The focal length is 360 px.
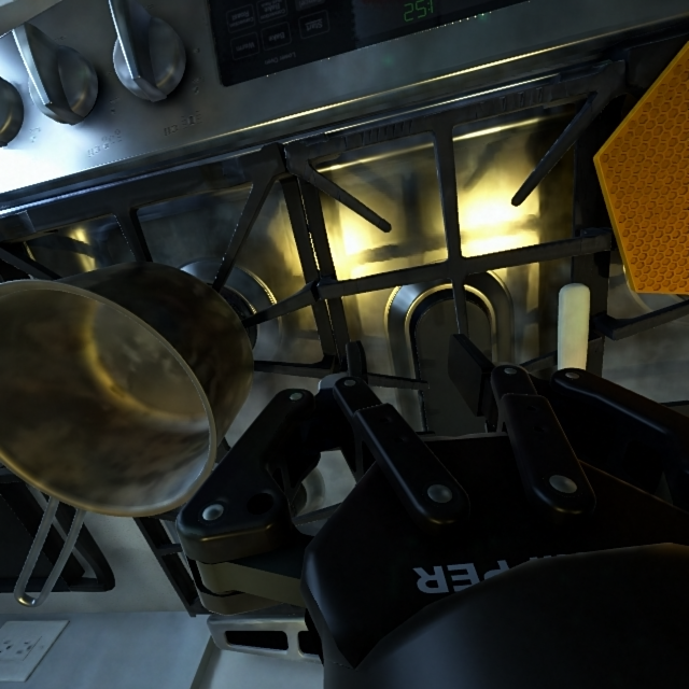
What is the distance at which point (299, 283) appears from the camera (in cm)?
36.5

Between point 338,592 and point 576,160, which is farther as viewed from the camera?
point 576,160

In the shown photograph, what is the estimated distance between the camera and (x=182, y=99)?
0.849 ft

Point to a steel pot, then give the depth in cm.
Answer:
(121,409), 33.3 cm

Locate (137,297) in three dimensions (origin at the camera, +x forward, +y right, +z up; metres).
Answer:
(0.213, -0.123, 0.028)

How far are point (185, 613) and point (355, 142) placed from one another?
27.03 inches

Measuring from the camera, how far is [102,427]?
311mm

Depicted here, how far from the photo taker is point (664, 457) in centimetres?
9.2

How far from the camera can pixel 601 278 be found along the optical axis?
28.8 cm

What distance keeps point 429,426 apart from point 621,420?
283 millimetres

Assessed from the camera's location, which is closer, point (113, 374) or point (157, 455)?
point (157, 455)

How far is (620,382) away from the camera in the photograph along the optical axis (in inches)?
14.64

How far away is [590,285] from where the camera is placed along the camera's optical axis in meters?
0.291

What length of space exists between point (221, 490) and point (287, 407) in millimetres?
35

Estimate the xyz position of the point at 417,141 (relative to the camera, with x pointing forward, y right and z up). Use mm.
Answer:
(303, 61, 171)

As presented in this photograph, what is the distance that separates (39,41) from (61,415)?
26.7 centimetres

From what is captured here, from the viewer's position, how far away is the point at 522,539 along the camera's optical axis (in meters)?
0.070

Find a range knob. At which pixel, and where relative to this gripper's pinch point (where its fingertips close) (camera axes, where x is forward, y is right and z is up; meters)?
(140, 64), offset (0.062, -0.162, 0.188)

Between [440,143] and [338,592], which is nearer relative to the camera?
[338,592]
